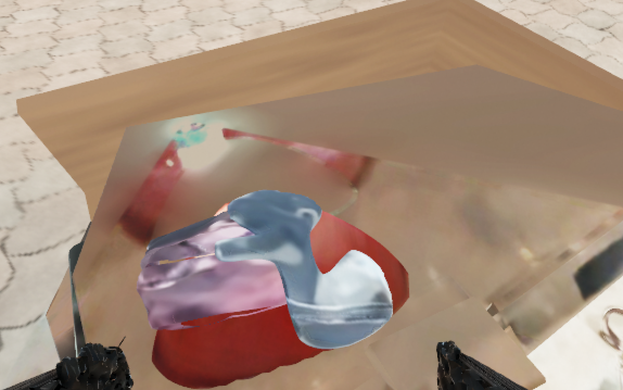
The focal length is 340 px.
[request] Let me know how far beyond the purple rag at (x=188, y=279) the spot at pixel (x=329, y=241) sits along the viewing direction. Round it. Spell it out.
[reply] six centimetres
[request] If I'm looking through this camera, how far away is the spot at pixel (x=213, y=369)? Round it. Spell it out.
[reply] twenty-one centimetres
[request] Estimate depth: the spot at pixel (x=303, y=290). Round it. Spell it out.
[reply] twenty-two centimetres
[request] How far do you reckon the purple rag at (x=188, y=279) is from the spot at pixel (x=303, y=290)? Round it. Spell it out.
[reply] seven centimetres
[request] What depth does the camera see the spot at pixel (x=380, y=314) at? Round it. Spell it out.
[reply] twenty-two centimetres
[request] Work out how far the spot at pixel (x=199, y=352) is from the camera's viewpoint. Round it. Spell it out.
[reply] twenty-two centimetres
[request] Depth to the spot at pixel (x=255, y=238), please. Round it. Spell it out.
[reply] twenty-three centimetres
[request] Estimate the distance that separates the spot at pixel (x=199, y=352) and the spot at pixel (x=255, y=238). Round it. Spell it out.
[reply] eight centimetres
